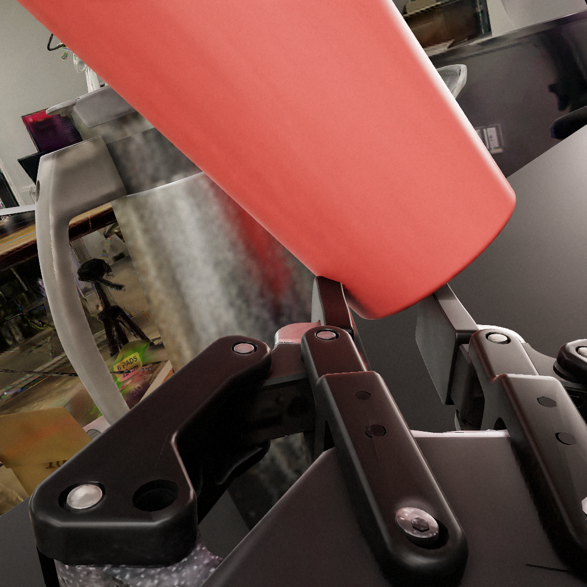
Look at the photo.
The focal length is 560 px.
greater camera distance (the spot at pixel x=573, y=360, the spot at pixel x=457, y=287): the spot at pixel x=457, y=287
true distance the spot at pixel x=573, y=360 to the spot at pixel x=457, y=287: 38.3 cm
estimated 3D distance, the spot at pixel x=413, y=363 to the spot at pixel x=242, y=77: 30.9 cm
